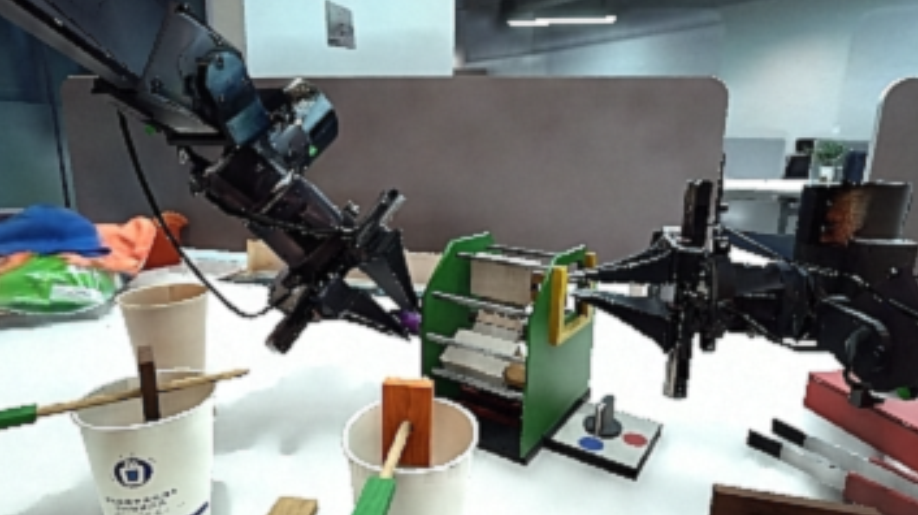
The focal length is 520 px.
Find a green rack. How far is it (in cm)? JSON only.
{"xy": [560, 420], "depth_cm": 43.3}
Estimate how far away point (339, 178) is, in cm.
91.8
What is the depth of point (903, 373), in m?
0.284
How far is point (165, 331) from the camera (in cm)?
45.2
